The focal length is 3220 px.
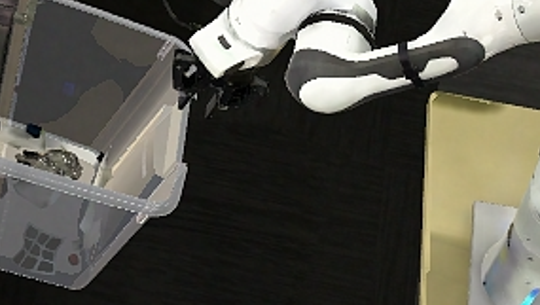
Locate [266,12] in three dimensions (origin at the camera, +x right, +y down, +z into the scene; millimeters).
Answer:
(-5, -178, 4097)

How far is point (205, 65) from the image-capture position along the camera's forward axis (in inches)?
163.45

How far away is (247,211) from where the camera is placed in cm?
566.3

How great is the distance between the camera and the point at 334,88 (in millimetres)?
4065

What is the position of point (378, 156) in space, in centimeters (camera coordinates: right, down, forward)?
(19.4, 0.7, 577.7)

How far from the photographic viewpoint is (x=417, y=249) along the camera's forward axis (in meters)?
5.682

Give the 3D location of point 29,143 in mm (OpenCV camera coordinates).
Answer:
(-341, -13, 4567)

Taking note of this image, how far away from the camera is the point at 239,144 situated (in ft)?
18.824

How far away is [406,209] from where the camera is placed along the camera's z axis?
5.725 metres

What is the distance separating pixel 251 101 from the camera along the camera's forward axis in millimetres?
4303

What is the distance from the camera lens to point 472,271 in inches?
181.49

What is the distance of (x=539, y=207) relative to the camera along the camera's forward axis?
427.1cm
